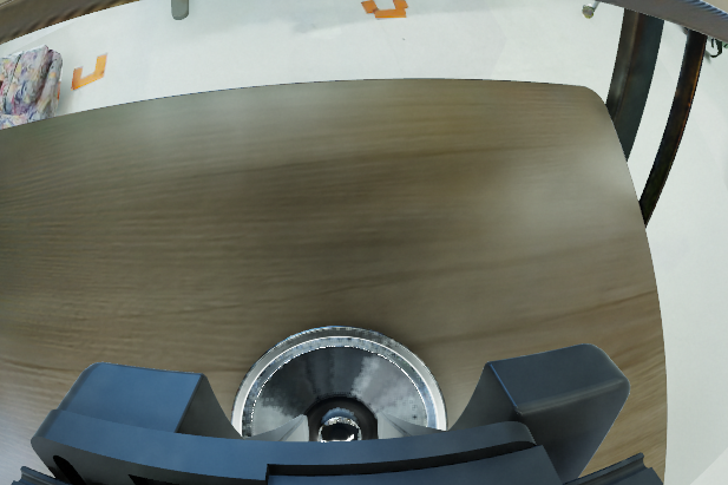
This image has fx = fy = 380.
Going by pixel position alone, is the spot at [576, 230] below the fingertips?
no
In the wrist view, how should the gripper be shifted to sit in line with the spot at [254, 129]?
4.5 centimeters left and 10.4 centimeters up
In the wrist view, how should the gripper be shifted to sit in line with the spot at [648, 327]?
18.3 centimeters right and 0.7 centimeters up
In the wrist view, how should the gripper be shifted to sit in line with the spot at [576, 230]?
13.3 centimeters right and 5.6 centimeters up
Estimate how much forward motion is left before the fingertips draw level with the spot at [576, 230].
6.3 centimeters
